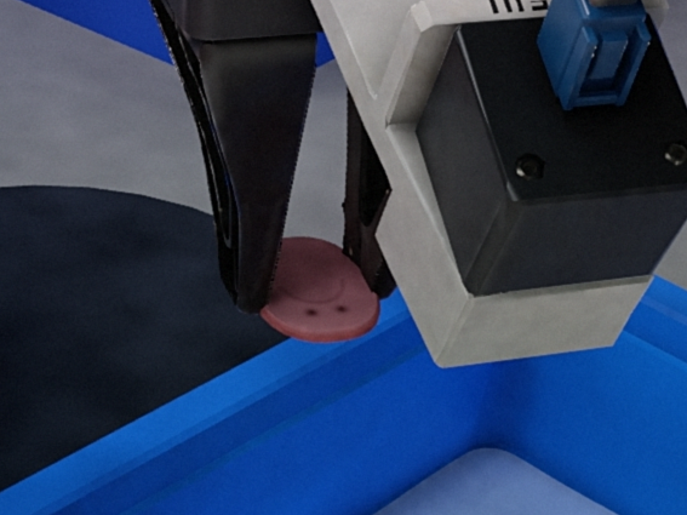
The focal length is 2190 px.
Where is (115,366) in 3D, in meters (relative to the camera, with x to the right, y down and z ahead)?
(-0.102, 0.049, 0.979)

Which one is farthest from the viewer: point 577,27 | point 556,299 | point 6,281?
point 6,281

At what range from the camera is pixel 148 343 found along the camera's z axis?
3.267 feet

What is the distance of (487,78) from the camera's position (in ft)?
0.950

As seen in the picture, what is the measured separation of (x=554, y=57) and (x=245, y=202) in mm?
108

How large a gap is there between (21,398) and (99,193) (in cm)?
18.1

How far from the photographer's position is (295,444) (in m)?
0.723

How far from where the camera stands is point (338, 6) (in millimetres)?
321

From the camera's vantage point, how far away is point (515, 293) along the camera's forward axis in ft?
0.992

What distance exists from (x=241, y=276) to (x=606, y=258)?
11.8cm

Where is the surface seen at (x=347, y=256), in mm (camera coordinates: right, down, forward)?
(1, 0, 429)

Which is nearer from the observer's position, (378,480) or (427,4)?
(427,4)

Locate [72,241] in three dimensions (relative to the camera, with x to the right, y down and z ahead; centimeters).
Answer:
(-13.2, -0.8, 106.6)

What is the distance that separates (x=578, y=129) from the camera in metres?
0.288

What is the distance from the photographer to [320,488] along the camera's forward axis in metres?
0.748

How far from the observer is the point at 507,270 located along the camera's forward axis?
0.968 ft

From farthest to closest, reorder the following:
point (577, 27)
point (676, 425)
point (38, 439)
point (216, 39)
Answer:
point (38, 439), point (676, 425), point (216, 39), point (577, 27)

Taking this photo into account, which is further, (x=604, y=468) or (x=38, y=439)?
(x=38, y=439)

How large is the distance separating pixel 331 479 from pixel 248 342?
25.7cm

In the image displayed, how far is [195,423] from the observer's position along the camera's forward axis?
0.685 m

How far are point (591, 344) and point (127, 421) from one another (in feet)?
2.095

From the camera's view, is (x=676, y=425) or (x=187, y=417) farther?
(x=676, y=425)

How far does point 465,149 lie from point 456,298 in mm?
23
